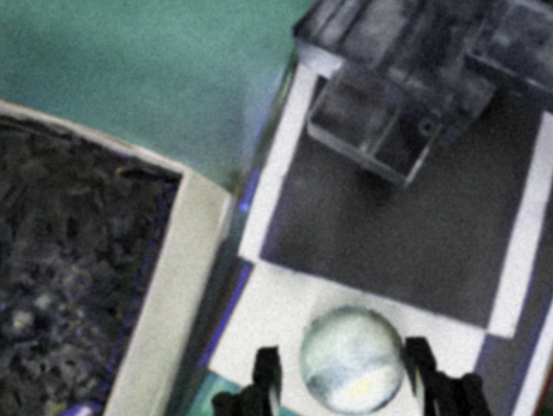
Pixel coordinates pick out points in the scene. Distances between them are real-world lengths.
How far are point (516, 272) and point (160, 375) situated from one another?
0.602ft

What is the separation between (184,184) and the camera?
16.9cm

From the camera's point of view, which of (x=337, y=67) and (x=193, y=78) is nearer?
(x=337, y=67)

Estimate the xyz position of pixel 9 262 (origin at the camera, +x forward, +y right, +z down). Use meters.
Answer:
(0.187, -0.110, 0.025)

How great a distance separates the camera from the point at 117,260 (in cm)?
18.2

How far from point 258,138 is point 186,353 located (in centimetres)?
12.5

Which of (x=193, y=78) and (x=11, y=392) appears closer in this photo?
(x=11, y=392)

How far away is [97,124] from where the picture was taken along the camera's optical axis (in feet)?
0.853

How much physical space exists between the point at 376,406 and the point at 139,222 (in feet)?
0.452

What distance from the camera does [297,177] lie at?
0.736 ft

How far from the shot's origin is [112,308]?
181mm

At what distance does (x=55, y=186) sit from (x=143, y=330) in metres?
0.080

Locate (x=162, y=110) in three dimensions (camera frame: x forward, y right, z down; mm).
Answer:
(256, -63, -54)

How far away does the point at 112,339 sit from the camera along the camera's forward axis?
0.590ft

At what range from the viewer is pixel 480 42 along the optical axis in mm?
180

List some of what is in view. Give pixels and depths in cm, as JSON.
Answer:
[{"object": "round disc", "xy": [366, 379], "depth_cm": 18.6}]

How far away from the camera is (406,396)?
0.651ft
